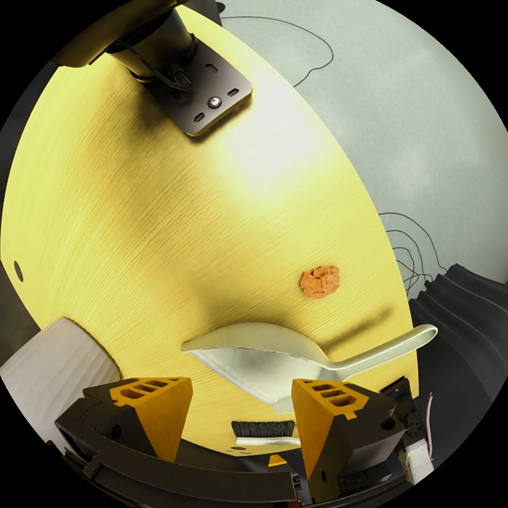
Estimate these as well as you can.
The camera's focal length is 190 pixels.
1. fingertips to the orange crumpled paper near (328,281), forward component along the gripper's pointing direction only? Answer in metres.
Around 0.07 metres.
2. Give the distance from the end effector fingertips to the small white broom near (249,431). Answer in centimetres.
Around 38 centimetres.
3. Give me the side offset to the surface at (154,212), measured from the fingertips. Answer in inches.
Left 4 inches.
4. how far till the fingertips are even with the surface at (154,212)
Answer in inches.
Around 3 inches.
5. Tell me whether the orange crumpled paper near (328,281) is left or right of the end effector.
Right.
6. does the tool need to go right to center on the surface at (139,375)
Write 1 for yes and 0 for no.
0
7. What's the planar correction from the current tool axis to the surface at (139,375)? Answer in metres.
Left 0.22 metres, down 0.16 metres.
